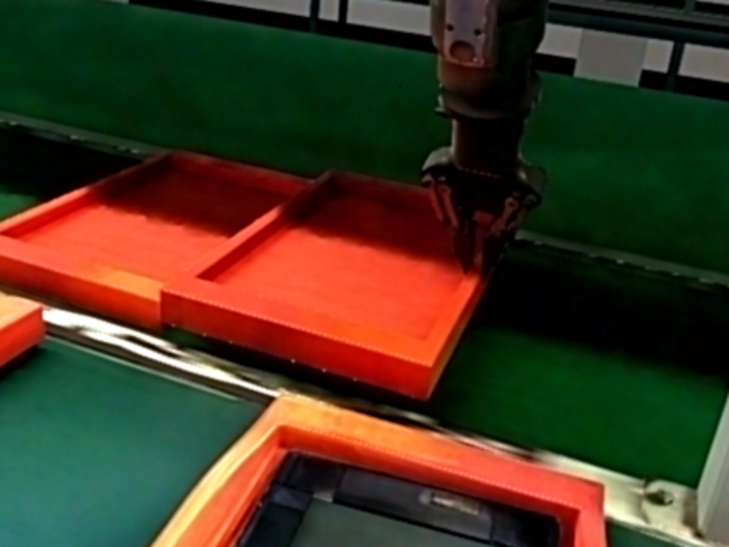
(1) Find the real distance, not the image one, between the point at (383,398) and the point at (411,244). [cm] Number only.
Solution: 17.9
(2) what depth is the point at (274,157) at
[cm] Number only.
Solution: 103.6
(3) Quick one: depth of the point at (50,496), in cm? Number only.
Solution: 46.7
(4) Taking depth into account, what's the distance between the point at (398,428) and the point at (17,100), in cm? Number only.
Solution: 94.3
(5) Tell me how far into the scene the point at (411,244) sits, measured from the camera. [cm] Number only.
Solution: 71.6
